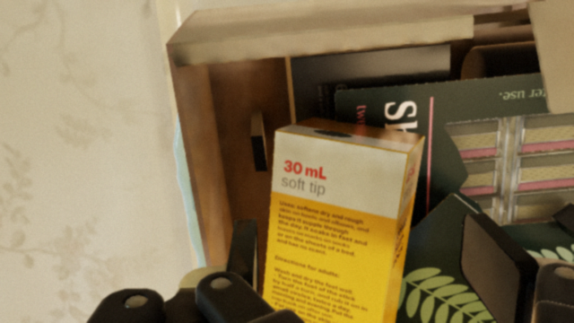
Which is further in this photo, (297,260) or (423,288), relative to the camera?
(423,288)

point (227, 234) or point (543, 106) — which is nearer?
point (543, 106)

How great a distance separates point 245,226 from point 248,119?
0.123 meters

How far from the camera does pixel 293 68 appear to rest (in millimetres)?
212

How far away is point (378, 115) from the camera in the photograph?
208mm

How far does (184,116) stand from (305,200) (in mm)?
53

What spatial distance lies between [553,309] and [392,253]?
0.257ft

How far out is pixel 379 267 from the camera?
0.575 feet

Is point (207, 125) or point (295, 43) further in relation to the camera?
point (207, 125)

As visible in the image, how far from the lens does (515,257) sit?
0.421ft

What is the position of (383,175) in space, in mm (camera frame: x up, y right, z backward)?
(-5, 32, -166)

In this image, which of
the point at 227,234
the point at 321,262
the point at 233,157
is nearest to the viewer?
the point at 321,262

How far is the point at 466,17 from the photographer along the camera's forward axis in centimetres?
15.8

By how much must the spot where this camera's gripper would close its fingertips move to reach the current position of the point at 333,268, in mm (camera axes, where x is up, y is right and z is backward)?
(-15, -6, -14)

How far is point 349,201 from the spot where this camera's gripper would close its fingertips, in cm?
1.2

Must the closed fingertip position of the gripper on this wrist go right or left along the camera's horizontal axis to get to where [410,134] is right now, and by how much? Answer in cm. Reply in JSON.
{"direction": "right", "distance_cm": 2.5}

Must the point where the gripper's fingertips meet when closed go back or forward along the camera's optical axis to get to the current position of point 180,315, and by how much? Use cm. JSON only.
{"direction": "back", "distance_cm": 5.7}

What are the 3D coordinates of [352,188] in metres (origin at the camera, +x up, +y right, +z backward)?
(-0.010, 0.023, -0.172)

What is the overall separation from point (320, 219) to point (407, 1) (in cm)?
10.0

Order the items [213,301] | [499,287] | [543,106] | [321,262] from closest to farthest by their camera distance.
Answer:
[213,301] < [499,287] < [321,262] < [543,106]

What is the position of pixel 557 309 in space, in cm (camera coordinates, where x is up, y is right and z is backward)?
(-2.9, 5.2, -9.6)

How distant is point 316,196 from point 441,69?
8.7cm

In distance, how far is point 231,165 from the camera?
0.274 m

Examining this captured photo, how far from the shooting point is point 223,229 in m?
0.239

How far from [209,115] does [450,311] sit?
143 millimetres

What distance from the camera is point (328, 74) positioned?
214 millimetres

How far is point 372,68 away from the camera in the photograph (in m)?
0.215
